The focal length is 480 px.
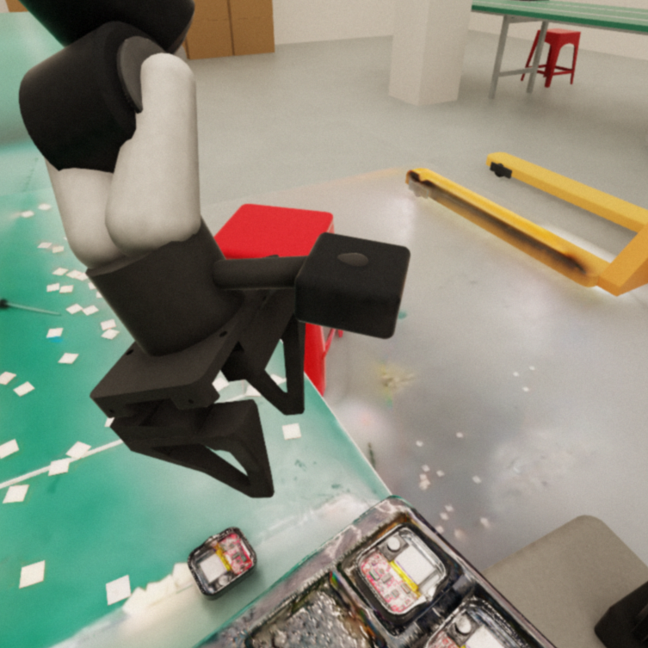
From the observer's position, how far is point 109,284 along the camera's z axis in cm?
20.2

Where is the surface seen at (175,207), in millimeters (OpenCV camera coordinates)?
(-60, -48, 196)

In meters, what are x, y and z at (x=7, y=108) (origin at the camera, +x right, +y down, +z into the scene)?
(-0.907, -0.619, 1.359)

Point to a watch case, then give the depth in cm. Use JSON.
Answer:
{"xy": [414, 577], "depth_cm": 26.3}

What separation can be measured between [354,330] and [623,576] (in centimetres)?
96.5

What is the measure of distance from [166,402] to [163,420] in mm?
13

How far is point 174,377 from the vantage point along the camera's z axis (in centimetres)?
20.1

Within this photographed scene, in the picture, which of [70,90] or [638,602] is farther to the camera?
[638,602]

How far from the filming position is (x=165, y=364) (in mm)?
213

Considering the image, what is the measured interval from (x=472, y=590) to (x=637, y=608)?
0.704 metres

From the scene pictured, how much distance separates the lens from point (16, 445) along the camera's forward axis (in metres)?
0.450

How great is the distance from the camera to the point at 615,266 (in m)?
1.820

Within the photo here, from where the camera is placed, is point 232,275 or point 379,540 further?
point 379,540

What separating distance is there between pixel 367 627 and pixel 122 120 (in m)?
0.255

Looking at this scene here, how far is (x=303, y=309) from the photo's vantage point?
19.3 centimetres

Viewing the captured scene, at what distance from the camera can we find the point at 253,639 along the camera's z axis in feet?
0.777

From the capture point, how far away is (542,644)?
23.6 centimetres

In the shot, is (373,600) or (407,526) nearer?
(373,600)
